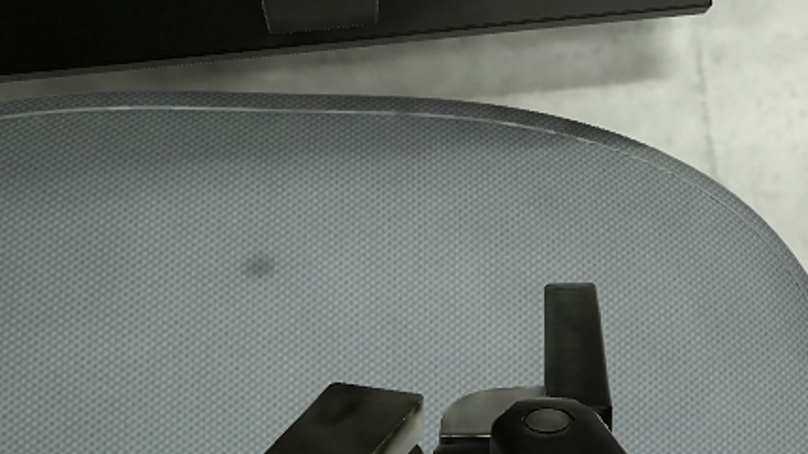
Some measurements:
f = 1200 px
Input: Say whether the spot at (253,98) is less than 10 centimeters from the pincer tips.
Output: No.
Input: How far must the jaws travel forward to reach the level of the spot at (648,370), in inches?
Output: 9.7
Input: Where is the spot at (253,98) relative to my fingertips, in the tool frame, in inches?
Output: 5.6 left, 1.7 down and 12.1 forward
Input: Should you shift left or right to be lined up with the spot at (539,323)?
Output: left
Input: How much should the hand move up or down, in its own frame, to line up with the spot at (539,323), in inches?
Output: 4.6 down
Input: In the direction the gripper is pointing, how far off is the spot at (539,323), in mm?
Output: 253
